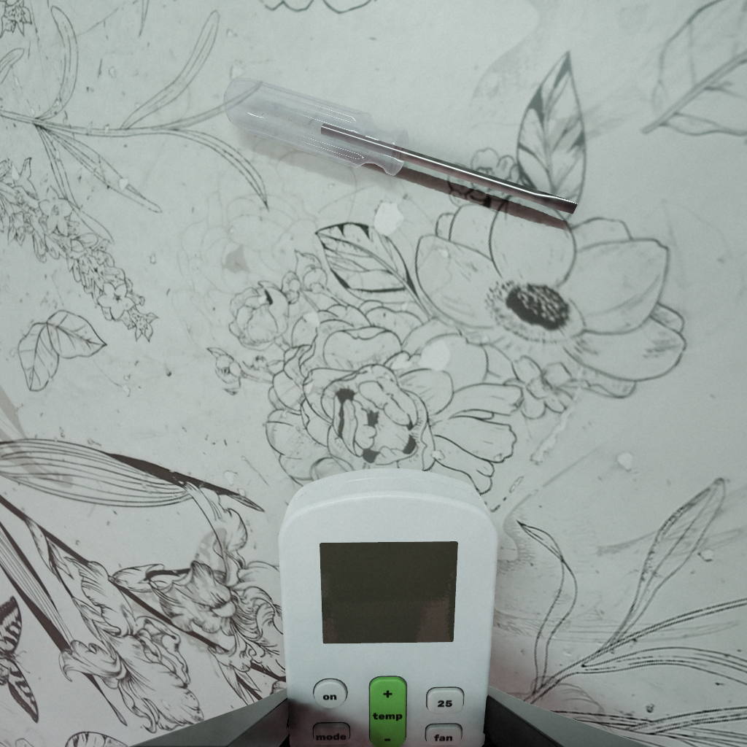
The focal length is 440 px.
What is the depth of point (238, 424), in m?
0.213
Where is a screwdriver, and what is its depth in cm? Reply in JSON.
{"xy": [308, 114], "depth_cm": 15.8}
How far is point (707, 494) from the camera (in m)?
0.158
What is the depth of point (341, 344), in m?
0.190
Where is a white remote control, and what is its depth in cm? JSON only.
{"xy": [386, 645], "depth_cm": 12.0}
